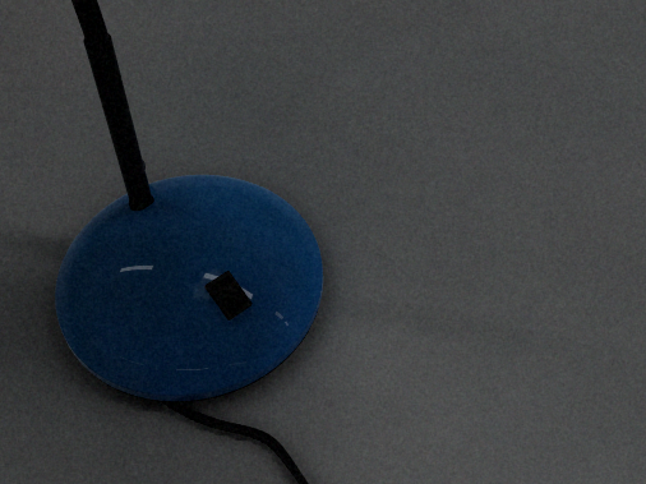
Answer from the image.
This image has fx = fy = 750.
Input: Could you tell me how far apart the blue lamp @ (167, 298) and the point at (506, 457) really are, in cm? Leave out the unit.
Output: 18.0
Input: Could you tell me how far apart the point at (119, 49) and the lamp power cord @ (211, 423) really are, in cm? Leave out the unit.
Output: 29.5
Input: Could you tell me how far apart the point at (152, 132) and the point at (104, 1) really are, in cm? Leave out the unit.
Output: 14.5
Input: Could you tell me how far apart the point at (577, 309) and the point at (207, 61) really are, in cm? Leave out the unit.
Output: 29.8
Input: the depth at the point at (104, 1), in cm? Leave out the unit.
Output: 56.9
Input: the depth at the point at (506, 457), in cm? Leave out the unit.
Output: 35.8
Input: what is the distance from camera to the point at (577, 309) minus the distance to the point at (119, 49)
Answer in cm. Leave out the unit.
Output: -13.5
